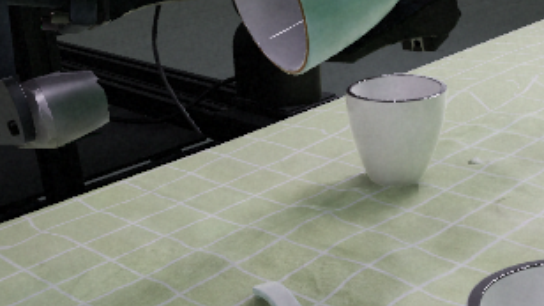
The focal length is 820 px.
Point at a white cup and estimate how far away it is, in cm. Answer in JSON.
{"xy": [378, 130], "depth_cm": 61.8}
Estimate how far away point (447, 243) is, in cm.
56.2
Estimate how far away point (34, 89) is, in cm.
27.9
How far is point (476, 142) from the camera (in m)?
0.73
